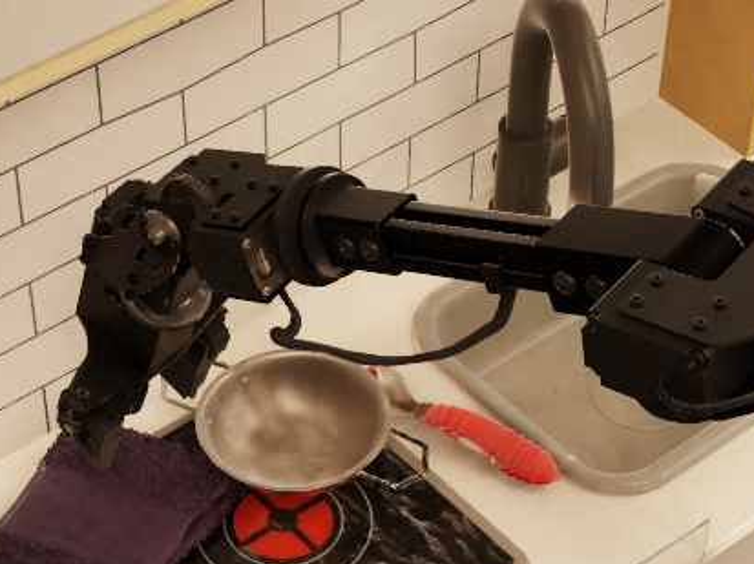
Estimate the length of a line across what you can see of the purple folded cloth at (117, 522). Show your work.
Actual size ≈ 8.9 cm
Edge pixels: (38, 467), (177, 563)
Size in the image = sqrt((177 - 38)^2 + (563 - 467)^2) = 169 px
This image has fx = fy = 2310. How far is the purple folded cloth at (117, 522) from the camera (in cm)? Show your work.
Depth = focal length * actual size / size in the image = 2310 * 8.9 / 169 = 121.7 cm
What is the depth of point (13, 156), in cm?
108.8
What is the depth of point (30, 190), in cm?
110.9
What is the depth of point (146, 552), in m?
1.137
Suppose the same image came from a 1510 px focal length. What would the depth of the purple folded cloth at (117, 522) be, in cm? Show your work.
Depth = focal length * actual size / size in the image = 1510 * 8.9 / 169 = 79.5 cm
